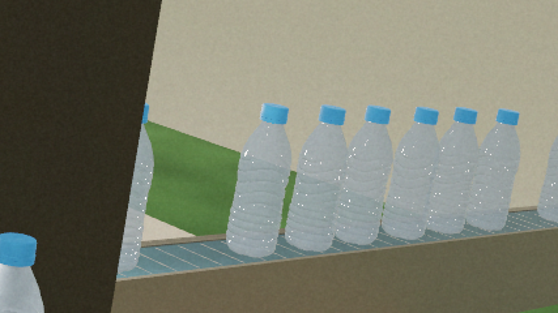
Seen from the camera, the bottle conveyor at <154, 269> lies at a depth of one hundred thirty-five centimetres.
Point <184, 260> has a depth from the camera of one hundred forty-one centimetres.
From point <184, 260> to the bottle conveyor at <154, 269> it is seven centimetres.
